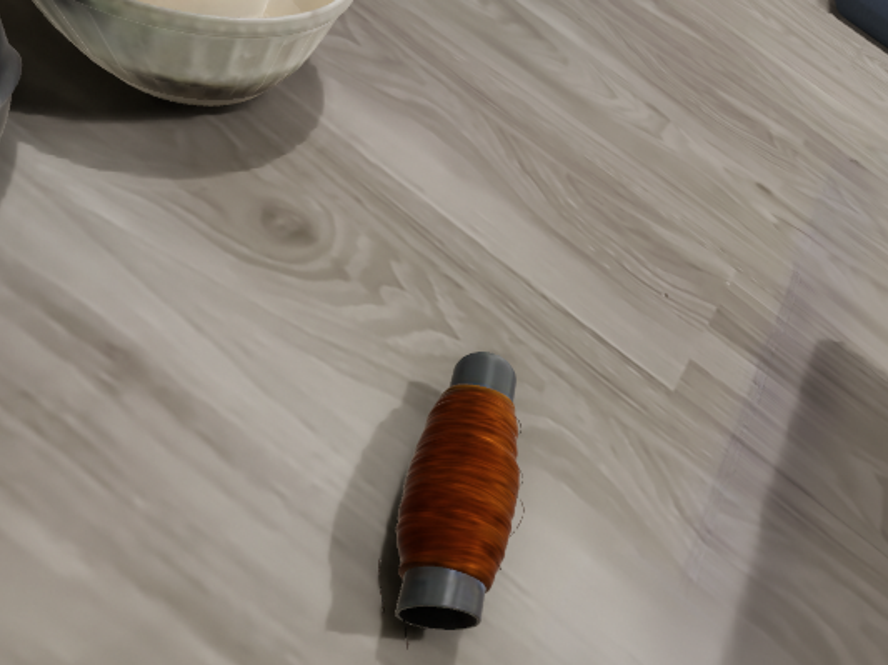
The copper wire spool length in inches? Roughly is fine. Just the number.
5

How wide should I open the fingers to get around the copper wire spool in inches? Roughly is fine. Just the number.
2

How far back from the lens is the copper wire spool in inches? Roughly is fine. Just the number.
10

